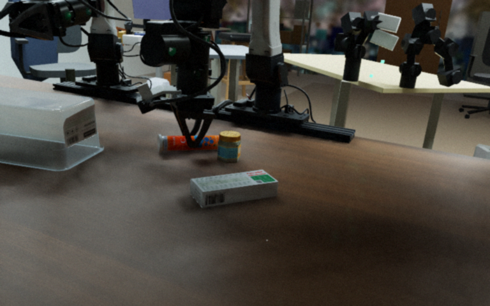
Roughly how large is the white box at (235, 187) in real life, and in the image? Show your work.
Actual span ≈ 13.1 cm
Edge pixels: (190, 194), (278, 182)
Span in the image = √((278 − 190)² + (194 − 182)²) = 89 px
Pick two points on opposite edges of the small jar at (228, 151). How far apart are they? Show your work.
Actual span ≈ 4.1 cm
Edge pixels: (217, 150), (240, 152)
Span in the image = √((240 − 217)² + (152 − 150)²) = 23 px
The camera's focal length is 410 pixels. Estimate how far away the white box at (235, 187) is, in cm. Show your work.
Distance from the camera = focal length × actual span / span in the image = 410 × 13.1 / 89 = 60.3 cm
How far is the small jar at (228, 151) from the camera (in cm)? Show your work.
Distance from the camera = focal length × actual span / span in the image = 410 × 4.1 / 23 = 73.1 cm
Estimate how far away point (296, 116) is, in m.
0.96
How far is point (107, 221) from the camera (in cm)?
52.2
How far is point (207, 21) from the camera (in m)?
0.69
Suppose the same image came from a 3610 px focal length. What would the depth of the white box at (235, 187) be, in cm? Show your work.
Distance from the camera = focal length × actual span / span in the image = 3610 × 13.1 / 89 = 531.4 cm
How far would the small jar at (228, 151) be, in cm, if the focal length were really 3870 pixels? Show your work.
Distance from the camera = focal length × actual span / span in the image = 3870 × 4.1 / 23 = 689.9 cm
